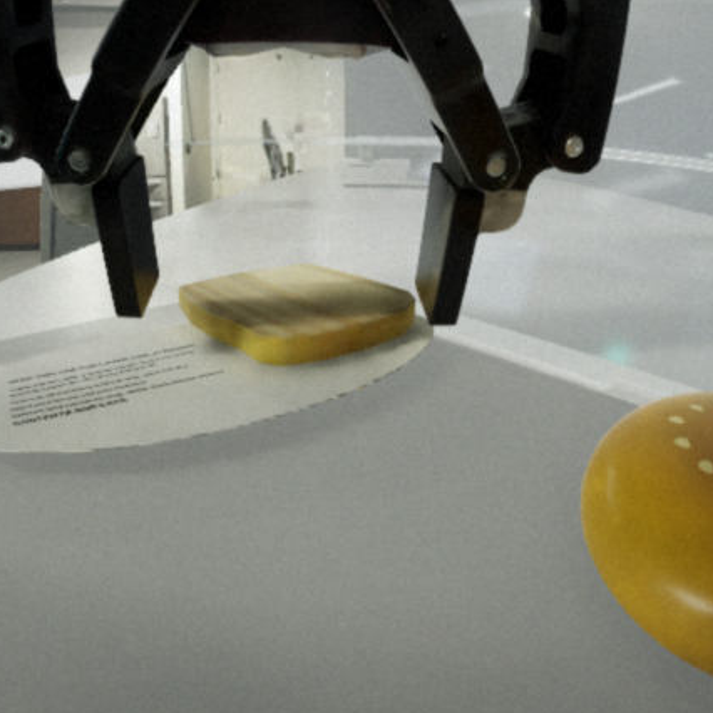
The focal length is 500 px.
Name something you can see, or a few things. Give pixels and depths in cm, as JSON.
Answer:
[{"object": "wooden toy bread slice", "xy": [322, 302], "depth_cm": 14.5}, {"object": "oval tag", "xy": [47, 415], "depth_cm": 9.3}]

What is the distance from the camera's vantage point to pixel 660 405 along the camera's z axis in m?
0.083

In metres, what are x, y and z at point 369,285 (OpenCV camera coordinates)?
(0.004, -0.023, 0.163)

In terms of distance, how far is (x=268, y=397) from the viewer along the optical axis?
109 mm

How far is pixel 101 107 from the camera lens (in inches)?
3.08

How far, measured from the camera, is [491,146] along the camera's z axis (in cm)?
9.2

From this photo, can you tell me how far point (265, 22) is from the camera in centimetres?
7.4

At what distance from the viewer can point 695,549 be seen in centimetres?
5.1

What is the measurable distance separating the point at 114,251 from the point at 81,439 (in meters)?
0.044

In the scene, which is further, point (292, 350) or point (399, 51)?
point (292, 350)

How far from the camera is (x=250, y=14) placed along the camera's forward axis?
7.3cm

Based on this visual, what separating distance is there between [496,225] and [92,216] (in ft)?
0.309

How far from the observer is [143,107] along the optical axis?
0.099 metres

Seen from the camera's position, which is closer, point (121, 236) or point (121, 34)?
point (121, 34)

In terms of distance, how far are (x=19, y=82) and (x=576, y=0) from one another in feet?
0.412

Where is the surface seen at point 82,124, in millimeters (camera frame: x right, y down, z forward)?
(-54, -45, 80)

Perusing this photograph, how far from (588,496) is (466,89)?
75 millimetres
